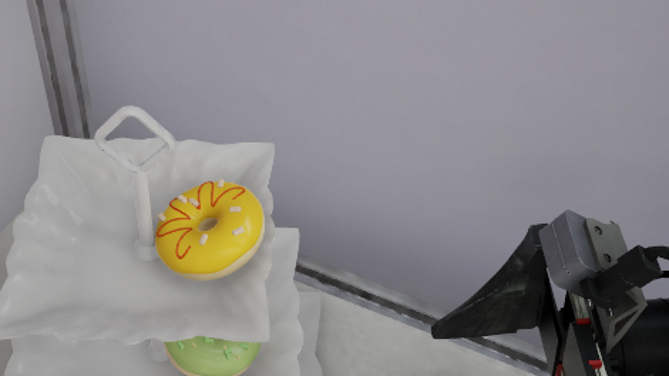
For my lab report, what is the width of the yellow donut located at (209, 251)?
65 mm.

